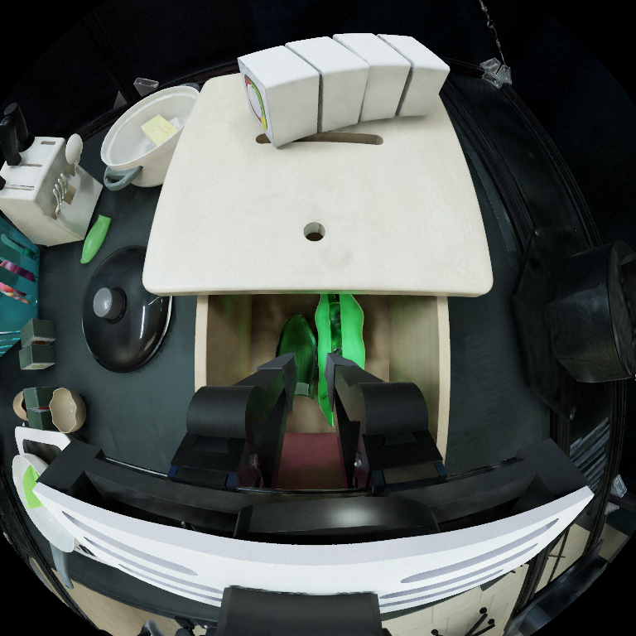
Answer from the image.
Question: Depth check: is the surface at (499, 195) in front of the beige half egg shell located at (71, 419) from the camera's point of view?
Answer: nope

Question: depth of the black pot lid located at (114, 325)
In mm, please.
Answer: 184 mm

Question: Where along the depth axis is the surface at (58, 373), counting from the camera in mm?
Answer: 190 mm

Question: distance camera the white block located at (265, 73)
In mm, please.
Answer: 66 mm

